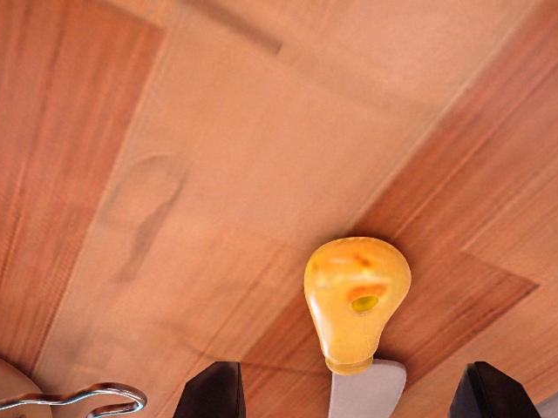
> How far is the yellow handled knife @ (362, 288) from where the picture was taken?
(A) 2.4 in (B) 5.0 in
B
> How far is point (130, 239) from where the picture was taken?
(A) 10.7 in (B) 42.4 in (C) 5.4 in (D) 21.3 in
C
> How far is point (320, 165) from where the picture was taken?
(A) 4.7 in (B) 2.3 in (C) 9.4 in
A
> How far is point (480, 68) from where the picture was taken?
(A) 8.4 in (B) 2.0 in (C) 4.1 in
C
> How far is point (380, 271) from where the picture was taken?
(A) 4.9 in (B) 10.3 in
A
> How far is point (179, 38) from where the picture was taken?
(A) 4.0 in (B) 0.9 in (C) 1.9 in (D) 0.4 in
A
